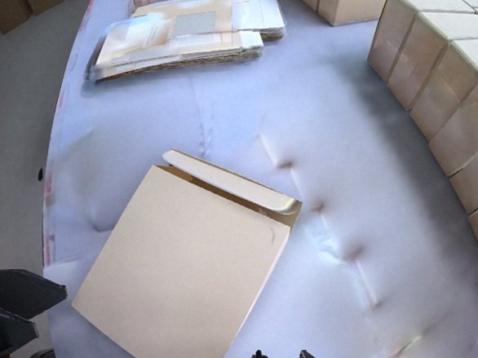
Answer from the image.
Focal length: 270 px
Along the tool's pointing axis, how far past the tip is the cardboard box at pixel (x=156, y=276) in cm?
4.5
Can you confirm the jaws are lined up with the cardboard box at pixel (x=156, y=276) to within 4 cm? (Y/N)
N.
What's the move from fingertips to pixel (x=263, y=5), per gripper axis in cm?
left by 0.5, then up by 23.7, then forward by 20.8
